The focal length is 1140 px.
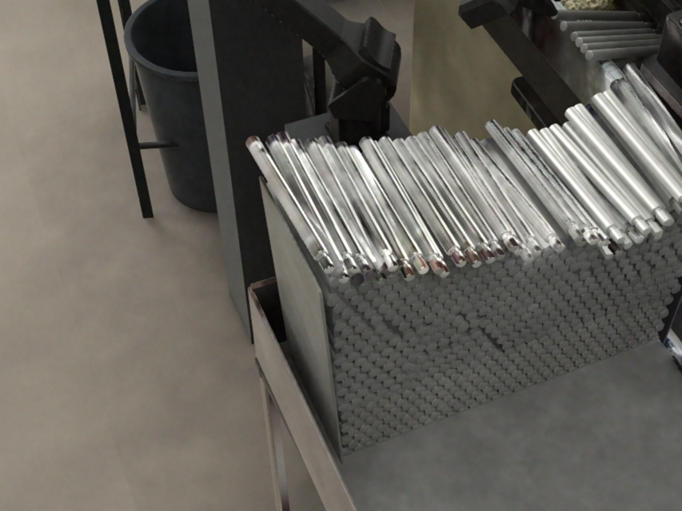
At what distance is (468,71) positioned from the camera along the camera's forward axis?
6.648 feet

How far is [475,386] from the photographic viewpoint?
1168 mm

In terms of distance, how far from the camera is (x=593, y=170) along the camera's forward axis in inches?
43.36

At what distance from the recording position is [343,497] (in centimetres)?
102.4

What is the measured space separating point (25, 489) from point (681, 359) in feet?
4.230

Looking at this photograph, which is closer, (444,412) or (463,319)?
(463,319)

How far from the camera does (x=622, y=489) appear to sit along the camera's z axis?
3.701 feet

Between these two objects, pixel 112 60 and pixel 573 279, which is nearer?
pixel 573 279

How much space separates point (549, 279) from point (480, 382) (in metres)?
0.145

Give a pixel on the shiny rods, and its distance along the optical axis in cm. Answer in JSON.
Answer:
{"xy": [330, 184], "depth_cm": 102.7}

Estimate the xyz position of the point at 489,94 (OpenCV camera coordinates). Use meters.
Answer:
(0.258, -0.279, 1.968)

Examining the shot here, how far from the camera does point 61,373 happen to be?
2.231 meters

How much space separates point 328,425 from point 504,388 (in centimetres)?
19.2

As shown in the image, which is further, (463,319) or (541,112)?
(541,112)

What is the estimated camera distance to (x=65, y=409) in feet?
7.132

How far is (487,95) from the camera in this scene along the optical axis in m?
1.978

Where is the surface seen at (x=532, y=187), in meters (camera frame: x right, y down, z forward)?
(0.180, -0.065, 1.071)

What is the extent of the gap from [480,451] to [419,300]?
222mm
